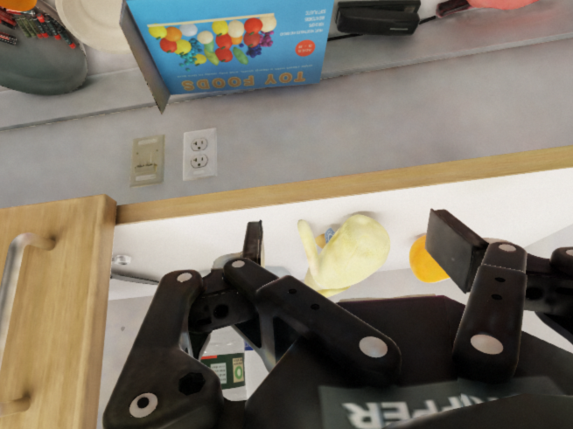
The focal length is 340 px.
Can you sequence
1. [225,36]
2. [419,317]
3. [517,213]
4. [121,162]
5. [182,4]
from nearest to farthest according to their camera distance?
[419,317], [517,213], [182,4], [225,36], [121,162]

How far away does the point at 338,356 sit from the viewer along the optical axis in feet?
0.251

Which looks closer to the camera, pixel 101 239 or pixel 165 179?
pixel 101 239

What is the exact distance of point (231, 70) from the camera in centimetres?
57.7

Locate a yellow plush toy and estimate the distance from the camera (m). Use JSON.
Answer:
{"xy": [363, 245], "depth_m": 0.268}

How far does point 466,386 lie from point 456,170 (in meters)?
0.210

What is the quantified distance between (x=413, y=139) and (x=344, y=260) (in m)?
0.444

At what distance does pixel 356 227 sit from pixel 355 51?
570 millimetres

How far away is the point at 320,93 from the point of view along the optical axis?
70.0 centimetres

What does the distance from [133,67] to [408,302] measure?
0.838 m

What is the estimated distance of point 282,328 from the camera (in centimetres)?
10.0

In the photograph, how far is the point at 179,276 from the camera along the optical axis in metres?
0.112

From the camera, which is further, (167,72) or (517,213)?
(167,72)

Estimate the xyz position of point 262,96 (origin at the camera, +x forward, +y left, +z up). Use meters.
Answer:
(0.713, 0.051, 0.250)

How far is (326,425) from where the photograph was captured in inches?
2.58

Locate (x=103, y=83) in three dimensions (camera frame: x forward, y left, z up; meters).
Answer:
(0.755, 0.420, 0.300)

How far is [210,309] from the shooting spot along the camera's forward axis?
113mm

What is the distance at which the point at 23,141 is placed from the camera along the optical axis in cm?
73.5
